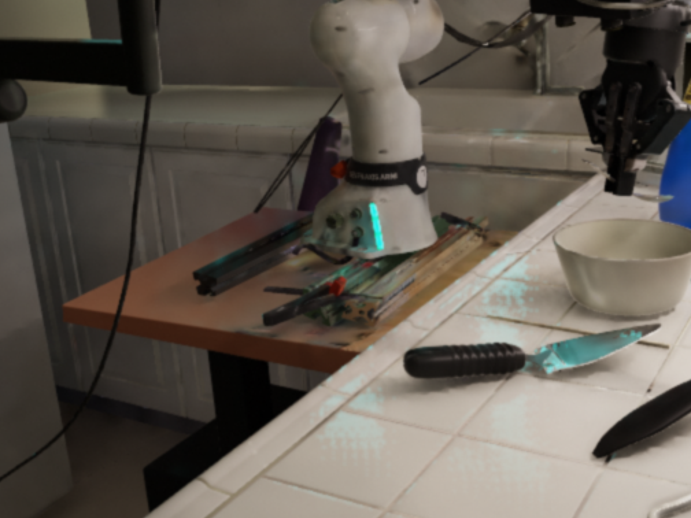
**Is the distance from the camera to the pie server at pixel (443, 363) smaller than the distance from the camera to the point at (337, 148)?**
Yes

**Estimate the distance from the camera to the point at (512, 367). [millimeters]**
About 753 millimeters

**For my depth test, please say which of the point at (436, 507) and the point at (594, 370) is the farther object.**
The point at (594, 370)

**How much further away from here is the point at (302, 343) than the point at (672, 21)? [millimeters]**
About 424 millimeters

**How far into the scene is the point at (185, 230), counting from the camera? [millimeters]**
About 2277 millimeters

